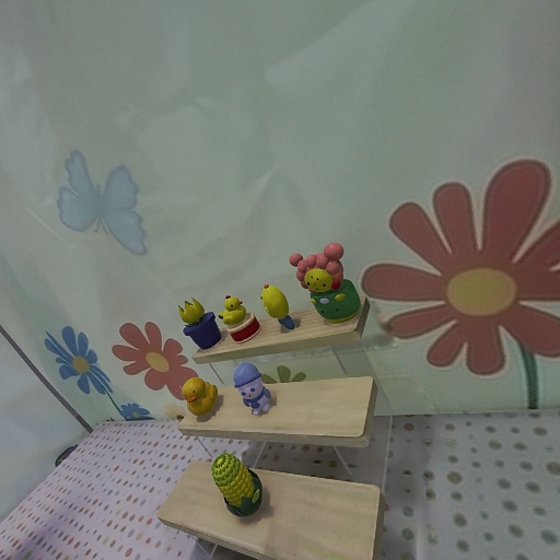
How far does the camera sit from the potted tulip figurine at 207,338 in metres? Roughly is fine.
Seen from the camera, the potted tulip figurine at 207,338 lies at a depth of 0.32 metres.
Which object lies further away from the lens, pixel 175,7 or the yellow chick figurine at 246,329?
For pixel 175,7 versus the yellow chick figurine at 246,329, the deeper object is the yellow chick figurine at 246,329.
Which of the yellow duck figurine at 206,393 and the colorful figurine at 314,275 is at the greater distance from the camera?
In this photo, of the yellow duck figurine at 206,393 and the colorful figurine at 314,275, the more distant one is the yellow duck figurine.
distance camera pixel 333,20
Use metres. Roughly is fine.
From the viewpoint of this photo, pixel 333,20 is 0.18 metres away.
what depth is the yellow fish figurine at 271,304 at
Use metres. Roughly is fine.
Measured from the camera, the yellow fish figurine at 271,304 is 0.26 metres away.
What's nearer the camera in this picture, pixel 85,237 or pixel 382,341?
Weighing pixel 85,237 against pixel 382,341 for camera distance, the nearer is pixel 382,341.
Tell which is farther away: the corn cob figurine at 248,498 or pixel 179,362.
Measured from the camera, the farther of the corn cob figurine at 248,498 and pixel 179,362 is pixel 179,362.
Depth reading at pixel 161,88 in metres? Roughly is fine.
In camera coordinates, pixel 161,88 has a depth of 0.24 metres.
